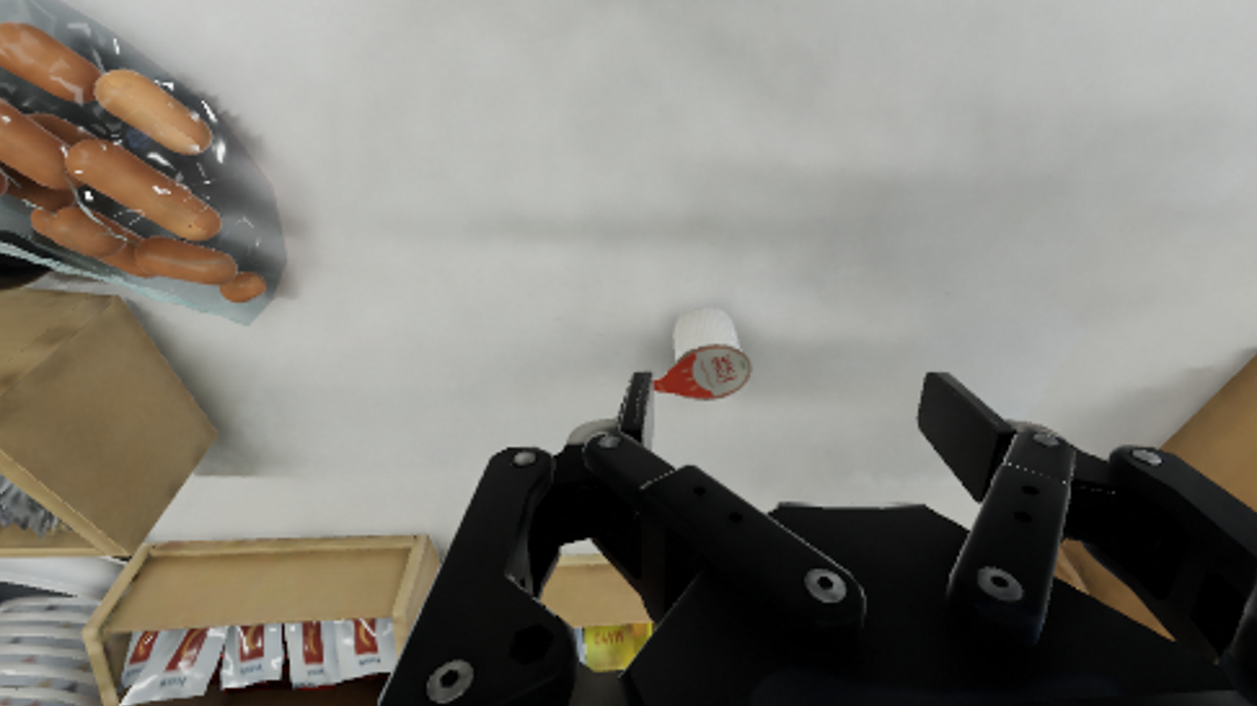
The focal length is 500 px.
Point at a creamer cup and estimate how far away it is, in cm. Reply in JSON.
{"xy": [702, 360], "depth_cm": 20.5}
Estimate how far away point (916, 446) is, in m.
0.322
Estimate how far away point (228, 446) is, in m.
0.256
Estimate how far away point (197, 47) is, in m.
0.140
